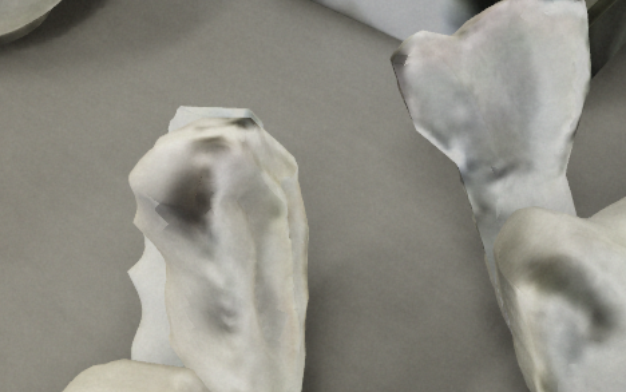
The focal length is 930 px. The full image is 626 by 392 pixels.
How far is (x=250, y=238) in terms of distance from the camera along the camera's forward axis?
0.798 feet

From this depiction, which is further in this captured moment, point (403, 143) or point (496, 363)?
point (403, 143)

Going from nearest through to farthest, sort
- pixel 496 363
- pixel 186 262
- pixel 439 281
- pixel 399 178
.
pixel 186 262
pixel 496 363
pixel 439 281
pixel 399 178

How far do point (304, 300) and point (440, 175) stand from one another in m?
0.129

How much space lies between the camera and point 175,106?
41.0 centimetres

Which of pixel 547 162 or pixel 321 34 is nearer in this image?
pixel 547 162

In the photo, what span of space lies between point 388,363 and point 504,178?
0.074m

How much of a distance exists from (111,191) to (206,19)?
0.118 meters

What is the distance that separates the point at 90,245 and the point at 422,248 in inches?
4.98

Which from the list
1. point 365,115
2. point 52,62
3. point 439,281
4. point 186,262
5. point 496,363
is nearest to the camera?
point 186,262

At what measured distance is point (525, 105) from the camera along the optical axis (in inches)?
11.91

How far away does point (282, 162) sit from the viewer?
0.256 meters

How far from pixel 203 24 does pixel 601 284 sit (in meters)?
0.257

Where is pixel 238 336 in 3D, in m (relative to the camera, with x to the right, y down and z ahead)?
(-0.020, 0.037, 0.244)

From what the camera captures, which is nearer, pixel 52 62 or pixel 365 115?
pixel 365 115

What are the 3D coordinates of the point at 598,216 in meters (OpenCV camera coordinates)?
(0.088, 0.006, 0.292)

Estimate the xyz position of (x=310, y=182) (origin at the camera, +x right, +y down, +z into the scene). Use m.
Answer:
(-0.001, -0.005, 0.376)

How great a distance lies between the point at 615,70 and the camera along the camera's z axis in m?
0.419

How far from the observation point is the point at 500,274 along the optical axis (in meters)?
0.277

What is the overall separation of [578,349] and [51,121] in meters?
0.251

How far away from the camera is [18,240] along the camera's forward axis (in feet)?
1.176

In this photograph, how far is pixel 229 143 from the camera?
0.237 m

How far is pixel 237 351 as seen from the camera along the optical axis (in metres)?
0.245
